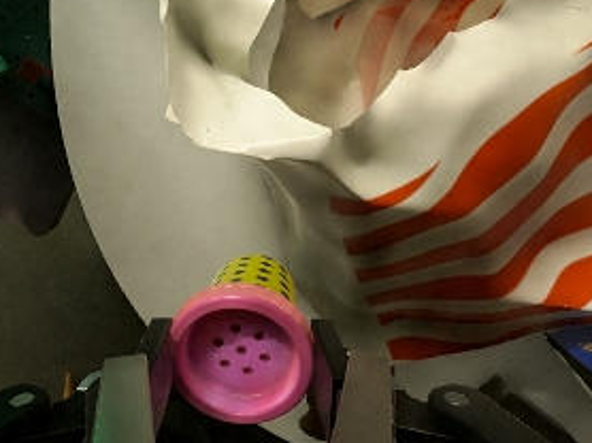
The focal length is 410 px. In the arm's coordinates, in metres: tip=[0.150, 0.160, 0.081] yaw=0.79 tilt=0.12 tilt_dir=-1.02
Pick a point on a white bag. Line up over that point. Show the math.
White bag: at (505, 73)
Going straight down, the gripper lands at: (241, 320)
Gap right in the image ≈ 0.152 m
Gap up in the image ≈ 0.093 m
Image right, in the arm's axes = (cos(yaw), sin(yaw)) = (cos(0.79), sin(0.79)) = (0.704, 0.710)
Image up, in the arm's axes = (-sin(yaw), cos(yaw)) = (-0.710, 0.704)
Move = gap right × image right + gap up × image up = 0.152 × (0.704, 0.710) + 0.093 × (-0.710, 0.704) = (0.041, 0.173) m
Target = tip + move = (0.150, 0.160) + (0.041, 0.173) = (0.191, 0.333) m
Length of the move = √(0.041² + 0.173²) = 0.178 m
Already lined up (within 0.02 m)? 0.178 ≥ 0.02, so no
